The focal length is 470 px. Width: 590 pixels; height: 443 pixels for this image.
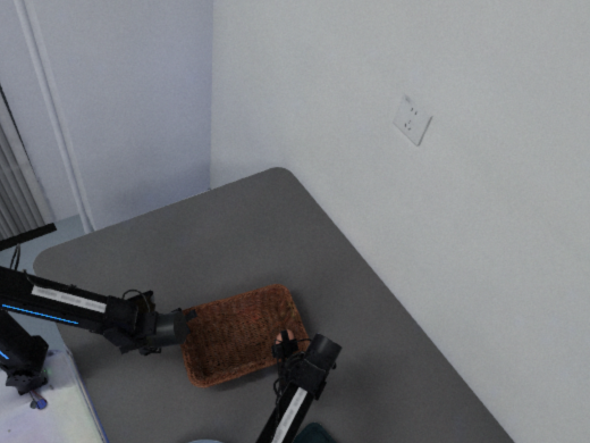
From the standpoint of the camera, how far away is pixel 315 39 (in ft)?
4.001

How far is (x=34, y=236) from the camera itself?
2.164 m

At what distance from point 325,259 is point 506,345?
54.1 centimetres

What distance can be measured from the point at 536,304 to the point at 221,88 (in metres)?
1.363

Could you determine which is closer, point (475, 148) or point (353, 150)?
point (475, 148)

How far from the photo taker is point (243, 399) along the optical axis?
3.642 ft

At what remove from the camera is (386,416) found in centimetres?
112.5

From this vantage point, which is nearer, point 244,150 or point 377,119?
point 377,119

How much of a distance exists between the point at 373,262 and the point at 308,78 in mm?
555

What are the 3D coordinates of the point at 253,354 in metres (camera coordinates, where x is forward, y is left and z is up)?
(1.162, 0.099, -0.323)

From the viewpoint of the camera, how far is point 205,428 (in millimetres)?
1062

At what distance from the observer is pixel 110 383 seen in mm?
1097

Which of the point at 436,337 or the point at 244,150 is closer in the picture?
the point at 436,337

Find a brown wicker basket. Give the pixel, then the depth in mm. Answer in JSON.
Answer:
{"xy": [195, 368], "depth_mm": 1089}

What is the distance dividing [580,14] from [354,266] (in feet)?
2.850

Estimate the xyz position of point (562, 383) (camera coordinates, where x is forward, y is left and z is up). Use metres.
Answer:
(0.937, -0.542, -0.328)

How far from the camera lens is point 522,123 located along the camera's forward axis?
80.6 centimetres

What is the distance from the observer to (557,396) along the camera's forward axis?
0.959 m
